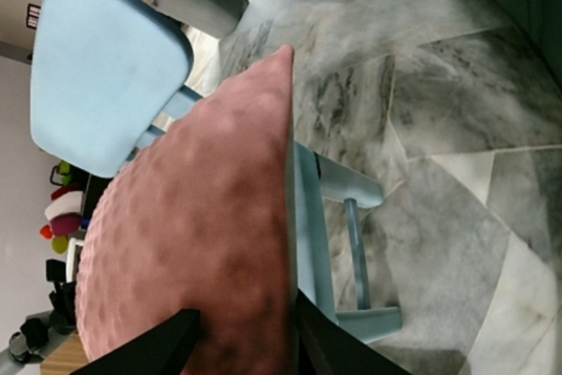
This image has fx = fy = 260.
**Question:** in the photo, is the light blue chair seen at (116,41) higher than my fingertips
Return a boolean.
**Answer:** true

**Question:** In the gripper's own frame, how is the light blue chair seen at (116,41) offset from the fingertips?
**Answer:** 14.1 cm left; 15.1 cm up; 16.5 cm forward

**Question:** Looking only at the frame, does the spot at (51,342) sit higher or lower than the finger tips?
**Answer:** lower

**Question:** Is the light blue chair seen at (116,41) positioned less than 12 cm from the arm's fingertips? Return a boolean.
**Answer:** false

